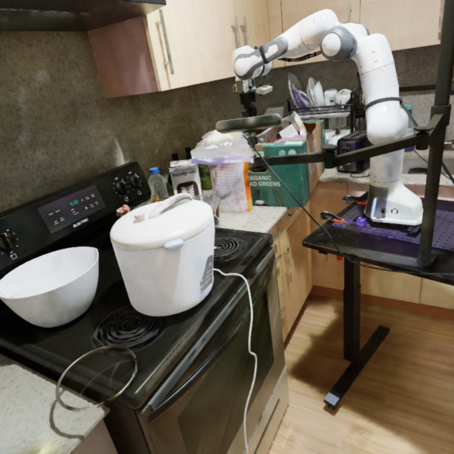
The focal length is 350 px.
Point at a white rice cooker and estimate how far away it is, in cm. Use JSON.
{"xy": [157, 233], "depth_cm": 82.9}
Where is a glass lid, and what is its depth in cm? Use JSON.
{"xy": [108, 381], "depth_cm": 72.8}
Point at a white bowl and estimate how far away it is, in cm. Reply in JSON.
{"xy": [73, 289], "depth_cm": 90.7}
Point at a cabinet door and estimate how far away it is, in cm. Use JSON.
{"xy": [173, 70], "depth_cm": 125.8}
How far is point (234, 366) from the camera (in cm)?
110.1
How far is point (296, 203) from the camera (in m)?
1.60
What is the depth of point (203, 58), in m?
1.48
